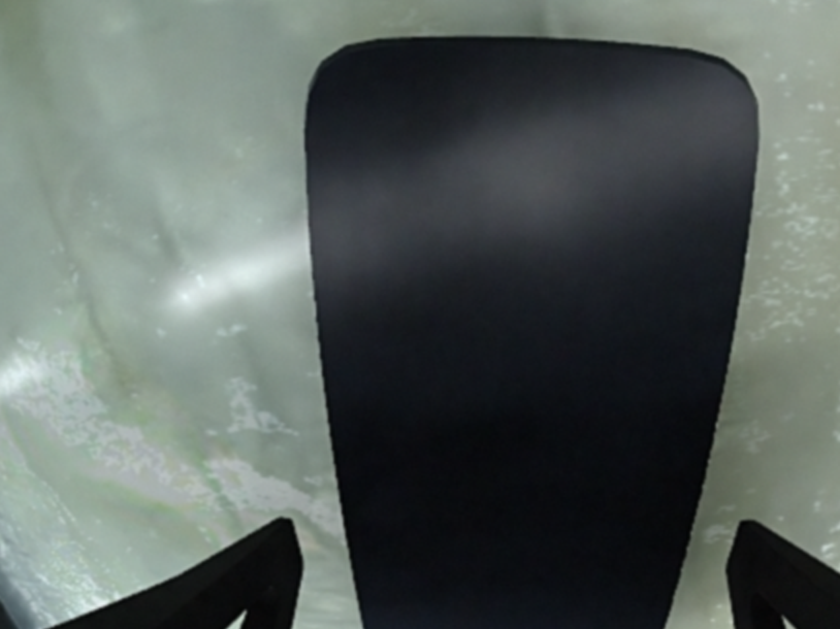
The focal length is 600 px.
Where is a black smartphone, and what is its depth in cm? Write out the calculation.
Location: (472, 418)
Edge pixels: (320, 368), (729, 368)
Span in pixels = 729 - 320 = 409 px
Actual span ≈ 7.5 cm
Distance = focal length * actual span / span in pixels = 600 * 7.5 / 409 = 11.0 cm
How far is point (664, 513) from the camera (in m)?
0.12
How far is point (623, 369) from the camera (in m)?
0.10
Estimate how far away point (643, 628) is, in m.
0.13
